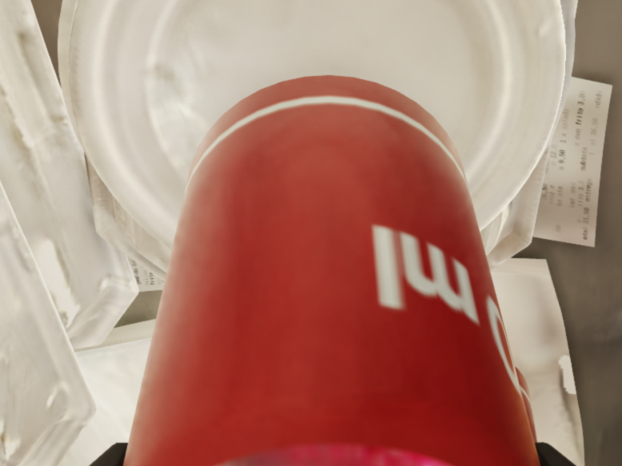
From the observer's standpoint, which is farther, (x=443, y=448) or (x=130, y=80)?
(x=130, y=80)

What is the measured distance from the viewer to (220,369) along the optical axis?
12.9cm

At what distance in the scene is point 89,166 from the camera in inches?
12.99

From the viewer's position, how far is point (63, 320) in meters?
0.351

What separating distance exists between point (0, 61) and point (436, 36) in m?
0.155

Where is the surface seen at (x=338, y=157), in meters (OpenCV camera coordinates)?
(0.005, -0.014, 0.170)

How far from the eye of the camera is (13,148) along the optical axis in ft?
1.057

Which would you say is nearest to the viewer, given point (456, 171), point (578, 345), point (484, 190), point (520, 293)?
point (456, 171)

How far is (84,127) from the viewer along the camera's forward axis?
0.246 m

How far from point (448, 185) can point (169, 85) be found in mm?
96

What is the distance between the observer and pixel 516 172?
10.09 inches

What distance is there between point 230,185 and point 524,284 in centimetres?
25.8

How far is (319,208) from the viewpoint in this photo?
0.156 metres

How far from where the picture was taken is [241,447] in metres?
0.118

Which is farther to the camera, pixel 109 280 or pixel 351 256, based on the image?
pixel 109 280

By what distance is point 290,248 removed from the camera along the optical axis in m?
0.147

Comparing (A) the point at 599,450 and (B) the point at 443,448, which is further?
(A) the point at 599,450

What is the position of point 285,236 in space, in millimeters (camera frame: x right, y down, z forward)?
(-4, 1, 151)

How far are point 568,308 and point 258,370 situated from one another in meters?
0.327

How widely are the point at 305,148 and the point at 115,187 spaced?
0.098 m

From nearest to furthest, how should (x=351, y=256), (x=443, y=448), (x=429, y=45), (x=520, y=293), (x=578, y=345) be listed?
1. (x=443, y=448)
2. (x=351, y=256)
3. (x=429, y=45)
4. (x=520, y=293)
5. (x=578, y=345)

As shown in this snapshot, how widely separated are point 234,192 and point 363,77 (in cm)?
8.7

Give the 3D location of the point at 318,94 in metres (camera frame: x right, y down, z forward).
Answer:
(0.002, -0.029, 0.192)
